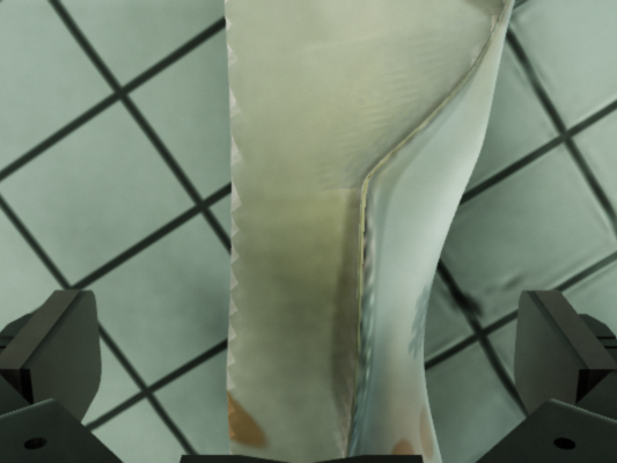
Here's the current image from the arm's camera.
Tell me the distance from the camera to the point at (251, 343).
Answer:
131 millimetres
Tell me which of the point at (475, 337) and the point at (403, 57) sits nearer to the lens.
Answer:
the point at (403, 57)
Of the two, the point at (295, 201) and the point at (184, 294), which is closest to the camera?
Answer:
the point at (295, 201)
